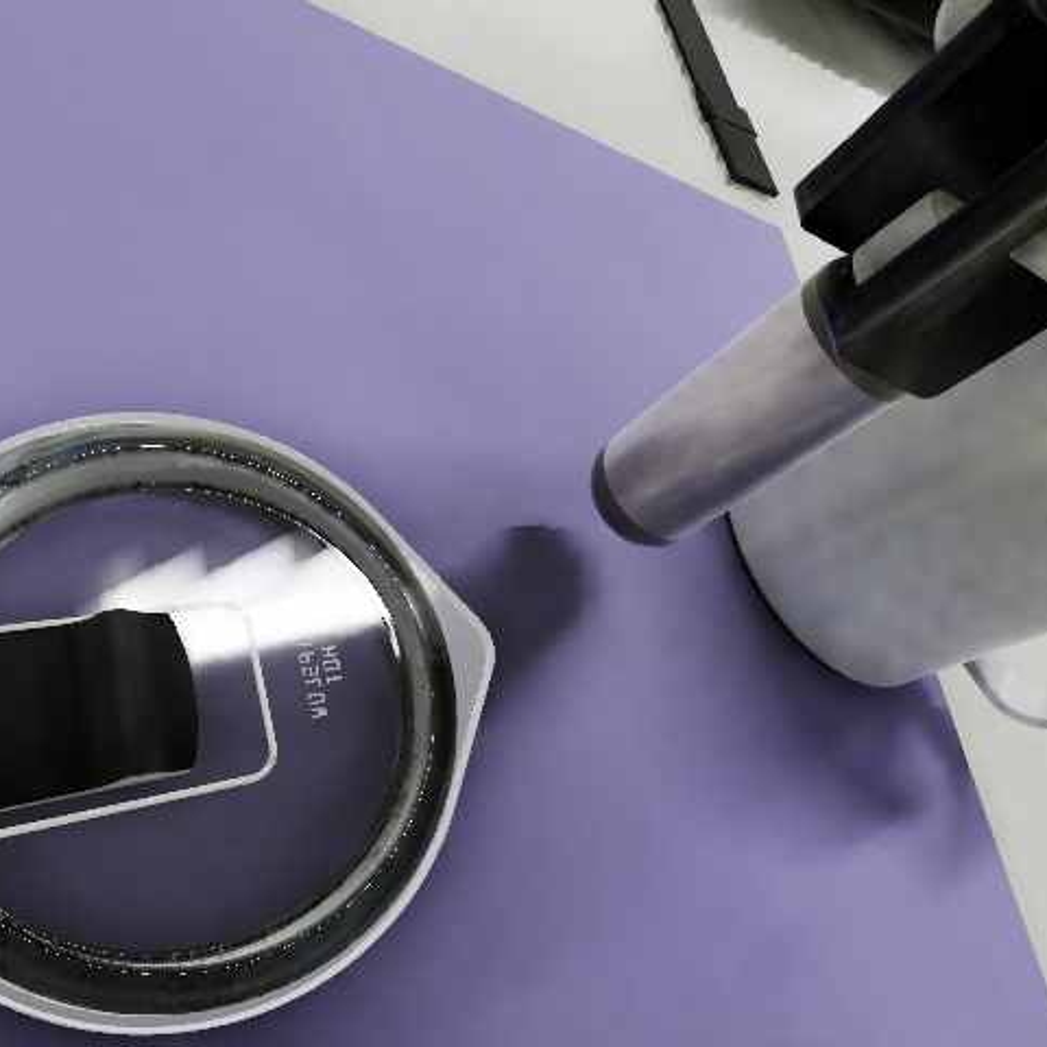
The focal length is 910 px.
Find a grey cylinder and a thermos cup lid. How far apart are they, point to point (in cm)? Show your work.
Grey cylinder: pixel (683, 456), depth ≈ 15.8 cm
Thermos cup lid: pixel (127, 810), depth ≈ 12.3 cm
Gap across the image ≈ 9.6 cm
Depth gap = 15.8 - 12.3 = 3.5 cm
Distance = sqrt(gap across the image^2 + depth gap^2) = sqrt(9.6^2 + 3.5^2) = 10.2 cm
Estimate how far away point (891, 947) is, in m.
0.200
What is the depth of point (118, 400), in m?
0.153
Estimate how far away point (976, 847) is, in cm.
23.4
